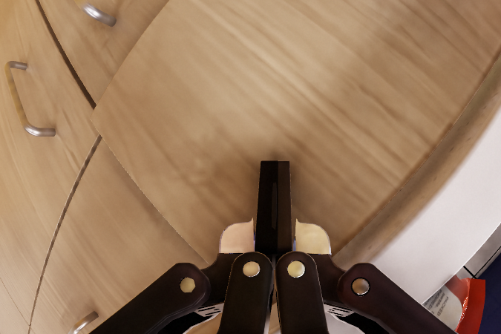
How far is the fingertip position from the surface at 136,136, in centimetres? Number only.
8.0
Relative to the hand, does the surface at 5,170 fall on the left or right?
left
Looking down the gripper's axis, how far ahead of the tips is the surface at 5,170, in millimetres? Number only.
44
